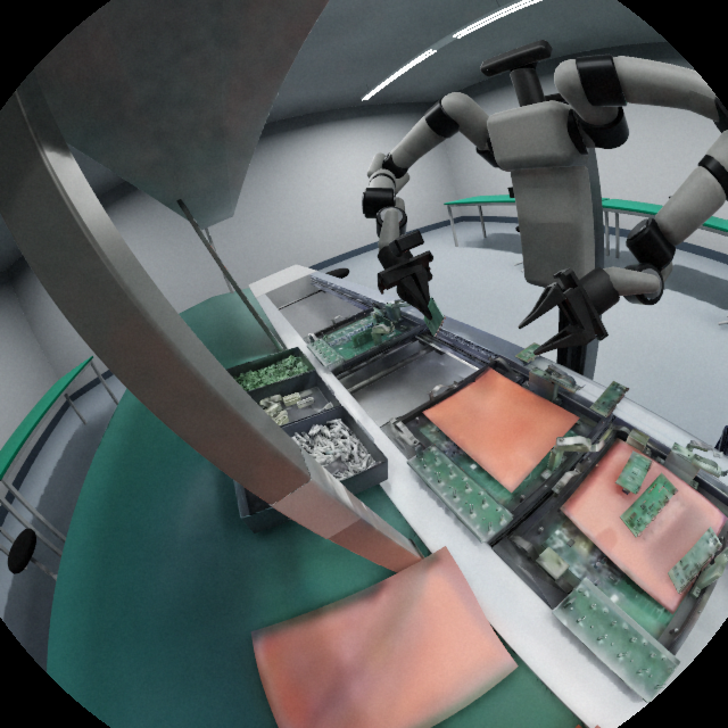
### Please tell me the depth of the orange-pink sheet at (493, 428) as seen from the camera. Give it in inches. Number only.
17.4

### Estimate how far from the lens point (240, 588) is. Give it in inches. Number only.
10.8

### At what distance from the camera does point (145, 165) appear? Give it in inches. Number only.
11.8

